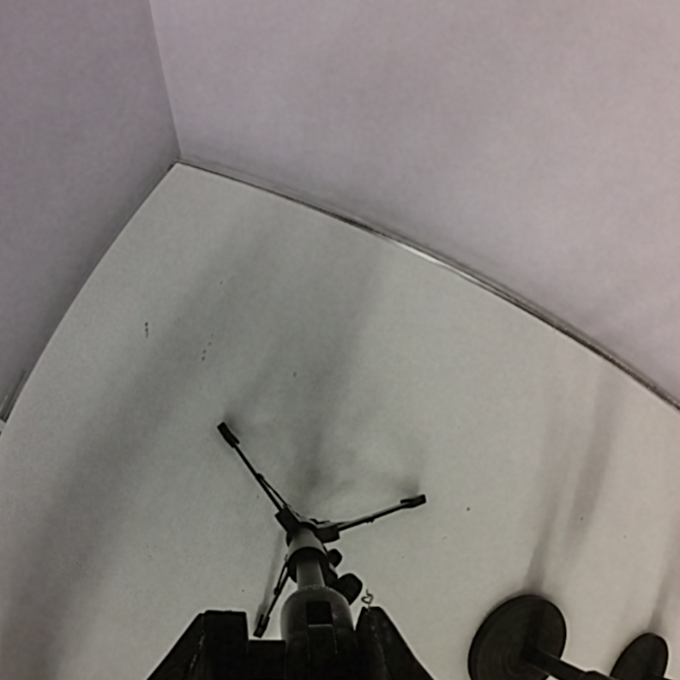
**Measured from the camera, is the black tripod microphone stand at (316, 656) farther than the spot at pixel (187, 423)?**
Nope.

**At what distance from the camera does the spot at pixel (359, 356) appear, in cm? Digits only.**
37.6

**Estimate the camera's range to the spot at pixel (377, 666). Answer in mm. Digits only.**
61

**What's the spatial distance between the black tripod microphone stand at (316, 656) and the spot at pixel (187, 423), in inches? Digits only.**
11.5

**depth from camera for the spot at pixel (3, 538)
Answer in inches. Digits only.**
10.2

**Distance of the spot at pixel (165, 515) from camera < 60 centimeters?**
Yep.

